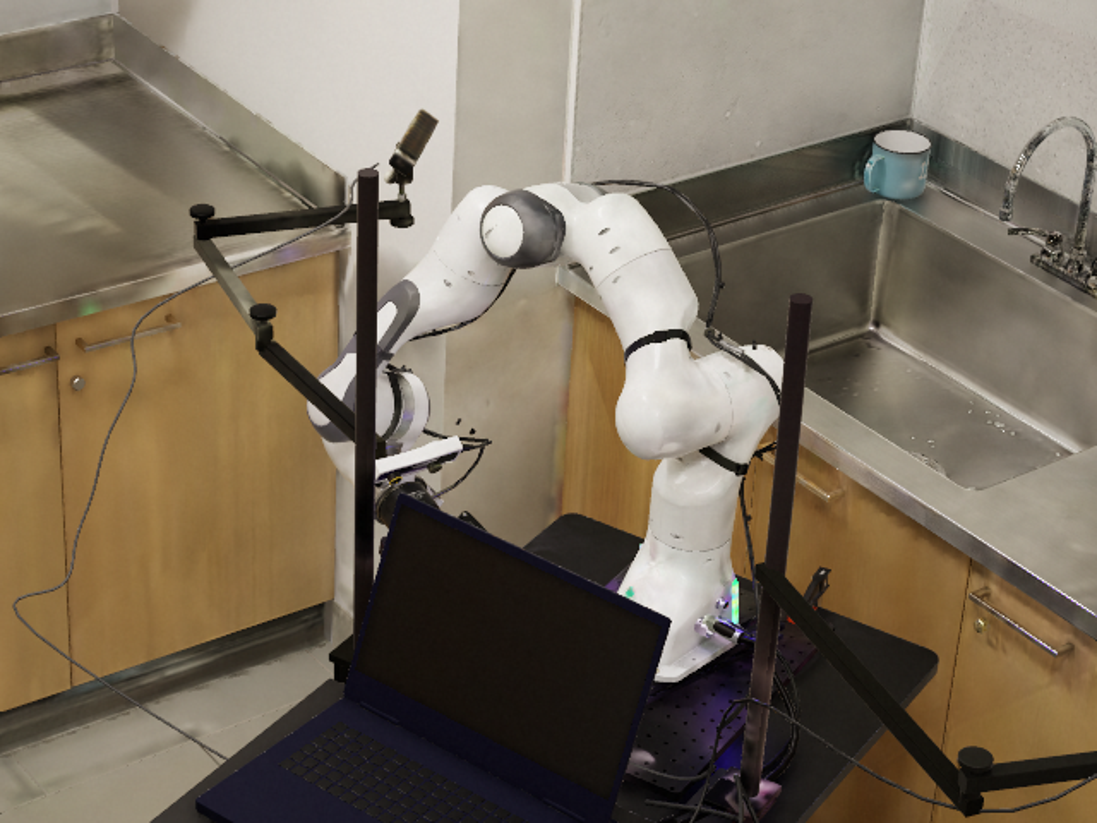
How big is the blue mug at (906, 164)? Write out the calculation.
Real size: about 10.4 cm
Edge pixels: (870, 159), (927, 168)
Apparent size = sqrt((927 - 870)^2 + (168 - 159)^2) = 58 px
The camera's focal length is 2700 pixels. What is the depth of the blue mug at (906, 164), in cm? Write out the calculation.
Depth = focal length * real size / apparent size = 2700 * 10.4 / 58 = 484.1 cm
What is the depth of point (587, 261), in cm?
346.8
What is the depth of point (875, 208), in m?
4.62
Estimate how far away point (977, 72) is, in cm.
452.4
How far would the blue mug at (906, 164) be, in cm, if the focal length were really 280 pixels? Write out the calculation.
Depth = focal length * real size / apparent size = 280 * 10.4 / 58 = 50.2 cm
